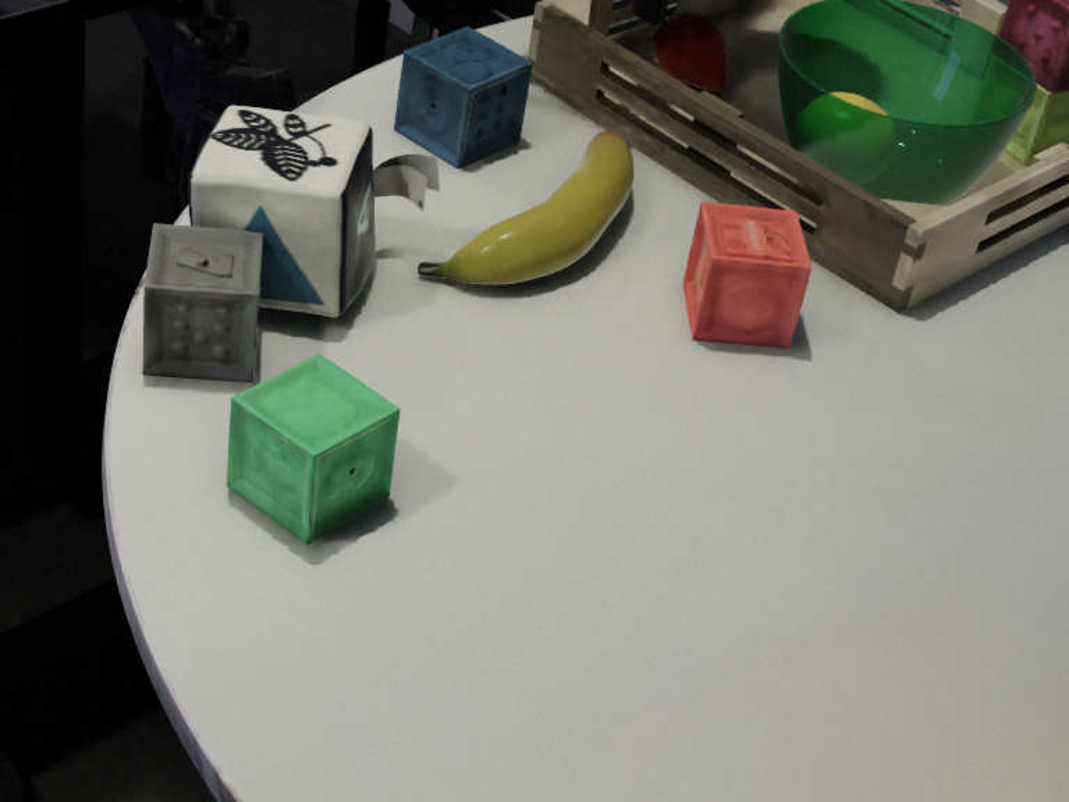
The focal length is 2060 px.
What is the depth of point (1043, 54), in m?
1.256
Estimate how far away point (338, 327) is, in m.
1.060
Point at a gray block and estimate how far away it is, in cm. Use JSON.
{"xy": [187, 265], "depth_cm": 99.7}
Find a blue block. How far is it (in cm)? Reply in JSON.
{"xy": [480, 102], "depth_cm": 118.6}
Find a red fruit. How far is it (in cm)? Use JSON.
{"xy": [681, 41], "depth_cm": 128.9}
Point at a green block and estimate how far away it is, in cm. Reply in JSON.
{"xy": [283, 449], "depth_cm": 91.2}
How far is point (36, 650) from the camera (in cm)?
169.3
